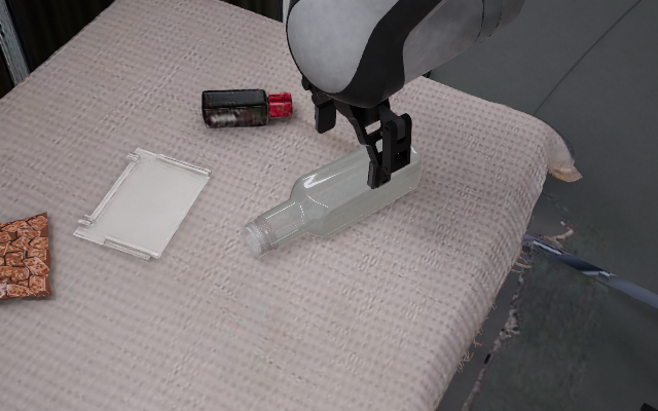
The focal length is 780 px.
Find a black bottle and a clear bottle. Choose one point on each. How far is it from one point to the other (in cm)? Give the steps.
Black bottle: pixel (224, 102), depth ≈ 92.5 cm
Clear bottle: pixel (315, 212), depth ≈ 80.7 cm
Difference across the image ≈ 16.9 cm
Depth difference = 92.5 - 80.7 = 11.8 cm
Straight-line distance = √(difference across the image² + depth difference²) = √(16.9² + 11.8²) = 20.6 cm
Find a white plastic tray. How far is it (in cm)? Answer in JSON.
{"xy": [119, 225], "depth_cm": 84.7}
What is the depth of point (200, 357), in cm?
75.6
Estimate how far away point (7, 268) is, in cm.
78.8
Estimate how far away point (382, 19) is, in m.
0.459
